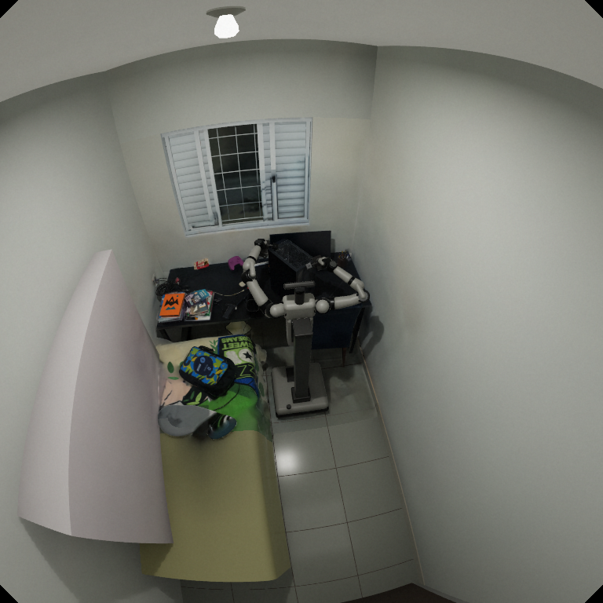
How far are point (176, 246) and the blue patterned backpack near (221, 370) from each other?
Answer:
128 cm
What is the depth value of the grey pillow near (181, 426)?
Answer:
172 cm
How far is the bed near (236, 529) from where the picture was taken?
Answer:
133 cm
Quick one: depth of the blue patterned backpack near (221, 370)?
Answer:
203 cm
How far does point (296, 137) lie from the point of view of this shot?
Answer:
198 cm
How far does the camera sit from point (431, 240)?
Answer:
142 cm
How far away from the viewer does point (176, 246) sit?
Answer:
249 cm
